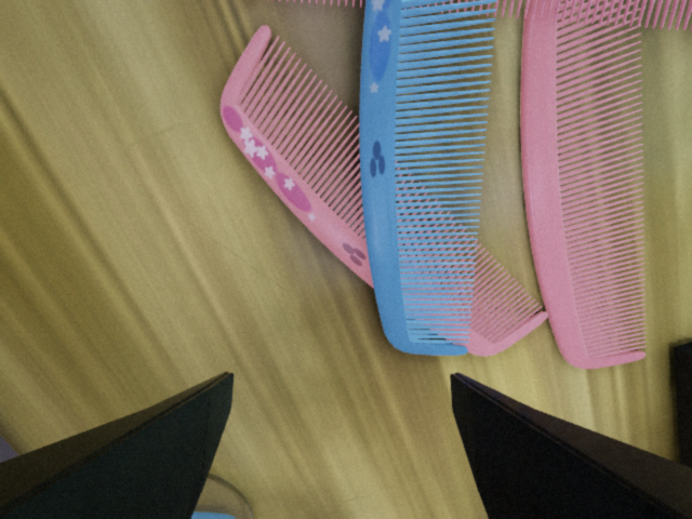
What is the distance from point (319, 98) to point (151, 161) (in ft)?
0.281

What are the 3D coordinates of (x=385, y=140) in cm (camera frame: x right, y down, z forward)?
(1.7, -5.2, 11.0)

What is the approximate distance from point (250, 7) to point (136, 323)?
0.167 metres

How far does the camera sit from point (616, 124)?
0.378 ft

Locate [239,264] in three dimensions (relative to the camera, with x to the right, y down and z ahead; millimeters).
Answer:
(-57, 3, 135)

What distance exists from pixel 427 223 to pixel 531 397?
13.2 cm

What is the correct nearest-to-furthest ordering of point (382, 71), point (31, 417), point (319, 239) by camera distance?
point (382, 71) < point (319, 239) < point (31, 417)

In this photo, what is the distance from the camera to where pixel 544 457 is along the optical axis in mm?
44

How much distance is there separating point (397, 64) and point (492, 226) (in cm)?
8.7

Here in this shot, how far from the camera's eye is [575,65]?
0.358 ft

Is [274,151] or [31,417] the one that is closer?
[274,151]

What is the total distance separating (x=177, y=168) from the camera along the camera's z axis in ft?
0.404

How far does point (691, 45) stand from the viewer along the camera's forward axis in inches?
4.34

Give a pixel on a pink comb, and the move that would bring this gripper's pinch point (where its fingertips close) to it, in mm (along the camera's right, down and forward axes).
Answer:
(250, 133), offset (-42, -107, 35)

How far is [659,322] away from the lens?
0.144m

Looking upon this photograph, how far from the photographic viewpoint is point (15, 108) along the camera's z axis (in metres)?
0.117

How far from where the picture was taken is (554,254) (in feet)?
0.424

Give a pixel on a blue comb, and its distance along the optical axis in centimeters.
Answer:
[374, 45], 10.1 centimeters

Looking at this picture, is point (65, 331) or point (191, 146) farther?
point (65, 331)
